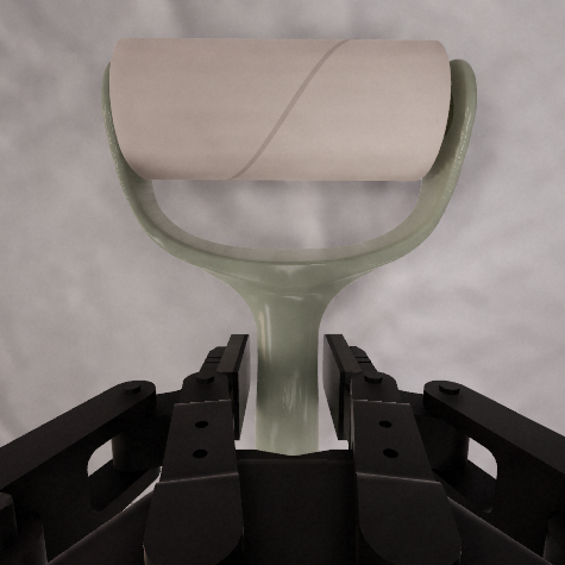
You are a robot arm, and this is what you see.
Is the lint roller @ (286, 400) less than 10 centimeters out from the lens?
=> No
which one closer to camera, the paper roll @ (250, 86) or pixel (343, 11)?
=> The paper roll @ (250, 86)
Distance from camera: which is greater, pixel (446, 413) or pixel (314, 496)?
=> Pixel (446, 413)
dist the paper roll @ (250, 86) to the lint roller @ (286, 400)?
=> Approx. 9.8 centimeters
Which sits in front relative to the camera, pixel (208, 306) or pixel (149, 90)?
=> Pixel (149, 90)
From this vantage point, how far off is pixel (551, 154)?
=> Approx. 16.0 centimeters
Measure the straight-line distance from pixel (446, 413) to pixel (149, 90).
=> Approx. 11.8 centimeters
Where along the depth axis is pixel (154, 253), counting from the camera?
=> Approx. 16.8 centimeters
